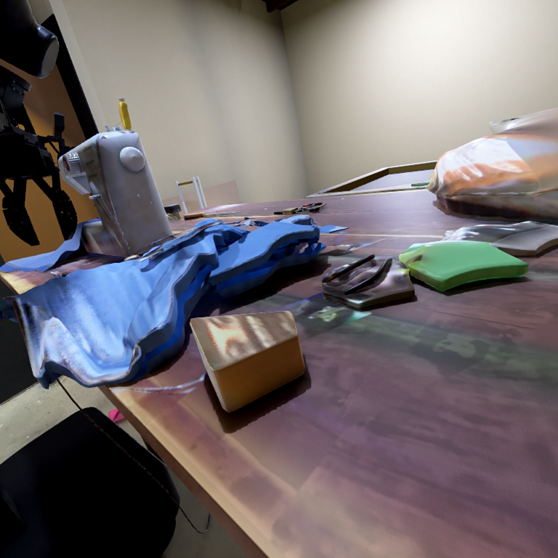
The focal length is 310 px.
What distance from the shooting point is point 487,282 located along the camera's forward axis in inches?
11.63

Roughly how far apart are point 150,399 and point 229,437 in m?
0.08

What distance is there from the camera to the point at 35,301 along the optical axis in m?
0.32

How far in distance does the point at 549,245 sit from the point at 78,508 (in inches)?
43.45

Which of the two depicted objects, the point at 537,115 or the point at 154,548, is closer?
the point at 537,115

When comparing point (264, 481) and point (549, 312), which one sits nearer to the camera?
point (264, 481)

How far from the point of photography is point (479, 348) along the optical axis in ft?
0.70

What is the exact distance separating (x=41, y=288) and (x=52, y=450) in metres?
0.96

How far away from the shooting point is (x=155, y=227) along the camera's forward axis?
0.72 metres

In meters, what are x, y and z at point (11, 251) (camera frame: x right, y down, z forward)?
(-1.674, -0.170, 1.929)

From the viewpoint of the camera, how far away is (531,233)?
0.35 metres

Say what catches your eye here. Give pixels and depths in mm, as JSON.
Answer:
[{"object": "crumpled blue jeans", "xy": [118, 315], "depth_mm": 326}, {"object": "green packet", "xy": [446, 269], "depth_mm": 297}, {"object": "white sewing machine", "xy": [123, 177], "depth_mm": 657}, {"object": "brown small box", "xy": [261, 345], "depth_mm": 206}]

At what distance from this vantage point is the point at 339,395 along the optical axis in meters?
0.20

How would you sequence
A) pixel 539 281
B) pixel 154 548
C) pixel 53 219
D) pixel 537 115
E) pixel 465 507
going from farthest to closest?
pixel 53 219
pixel 154 548
pixel 537 115
pixel 539 281
pixel 465 507

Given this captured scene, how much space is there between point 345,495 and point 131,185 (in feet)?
2.30

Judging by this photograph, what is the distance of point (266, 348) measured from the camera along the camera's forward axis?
204 mm

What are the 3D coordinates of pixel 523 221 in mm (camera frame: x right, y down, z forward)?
(340, -80, 429)

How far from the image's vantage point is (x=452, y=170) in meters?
0.51
